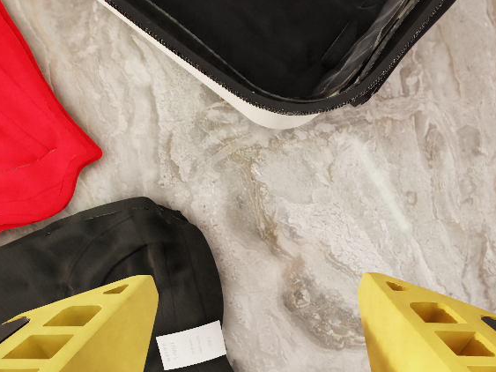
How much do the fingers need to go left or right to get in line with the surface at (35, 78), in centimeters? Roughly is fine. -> 17 centimeters to the left.
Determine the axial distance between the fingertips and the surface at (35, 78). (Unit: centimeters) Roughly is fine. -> 16 centimeters.
